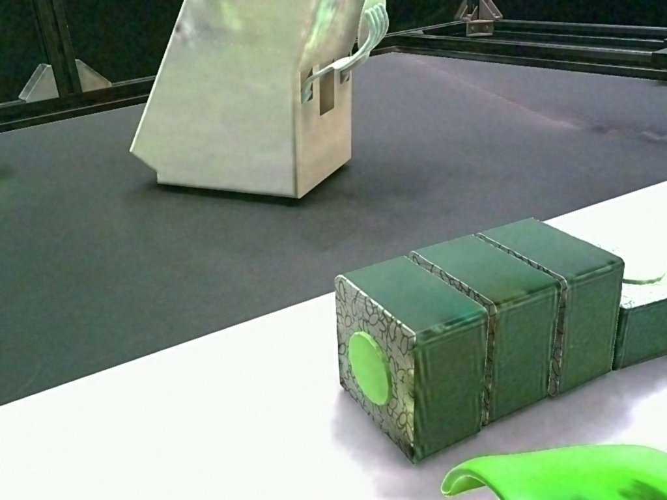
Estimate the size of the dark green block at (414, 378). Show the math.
Actual size ~ 5.0 cm
Opposite edges: (409, 259), (419, 461)
Size in pixels = sqrt((419 - 409)**2 + (461 - 259)**2) = 202 px
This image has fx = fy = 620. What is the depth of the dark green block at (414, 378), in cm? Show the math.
Distance from the camera = focal length * actual size / size in pixels = 620 * 5.0 / 202 = 15.3 cm
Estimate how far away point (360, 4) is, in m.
0.317
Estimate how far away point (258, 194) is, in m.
0.343
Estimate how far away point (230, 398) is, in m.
0.175
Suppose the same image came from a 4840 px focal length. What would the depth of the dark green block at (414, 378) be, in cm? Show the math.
Distance from the camera = focal length * actual size / size in pixels = 4840 * 5.0 / 202 = 119.8 cm
